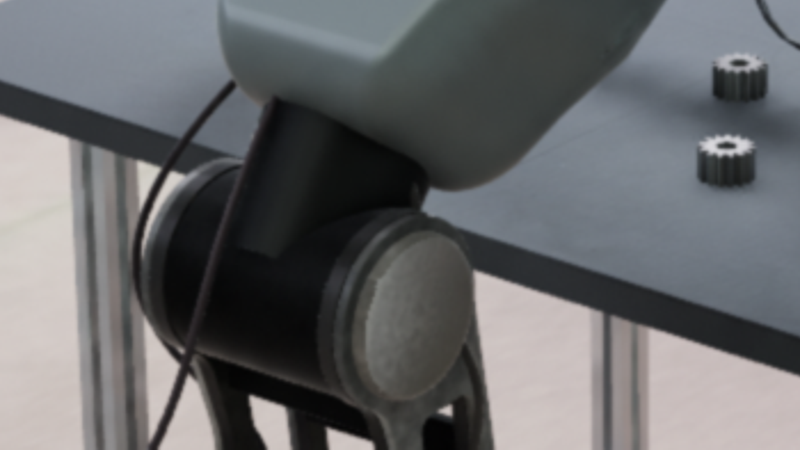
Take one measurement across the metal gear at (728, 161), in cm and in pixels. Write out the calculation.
True size ≈ 4.2 cm
Edges: (697, 161), (754, 161)
Size in pixels = 754 - 697 = 57 px
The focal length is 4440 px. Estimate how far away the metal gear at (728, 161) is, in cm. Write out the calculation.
Distance from the camera = focal length × true size / size in pixels = 4440 × 4.2 / 57 = 327.2 cm
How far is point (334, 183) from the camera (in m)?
2.693
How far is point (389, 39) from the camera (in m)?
2.659
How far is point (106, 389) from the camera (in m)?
3.629
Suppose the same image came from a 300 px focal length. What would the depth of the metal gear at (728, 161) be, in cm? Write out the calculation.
Distance from the camera = focal length × true size / size in pixels = 300 × 4.2 / 57 = 22.1 cm
